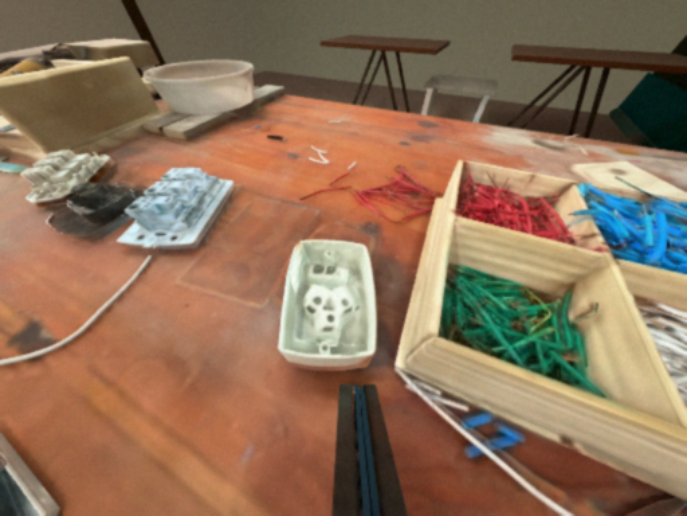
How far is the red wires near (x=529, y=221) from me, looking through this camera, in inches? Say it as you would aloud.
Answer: six inches
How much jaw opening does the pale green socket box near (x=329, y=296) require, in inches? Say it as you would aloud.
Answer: two inches
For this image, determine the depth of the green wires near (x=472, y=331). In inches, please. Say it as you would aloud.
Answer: five inches
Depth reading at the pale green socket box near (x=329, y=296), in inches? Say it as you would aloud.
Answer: five inches
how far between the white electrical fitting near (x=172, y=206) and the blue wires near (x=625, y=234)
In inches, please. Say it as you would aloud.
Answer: fourteen inches
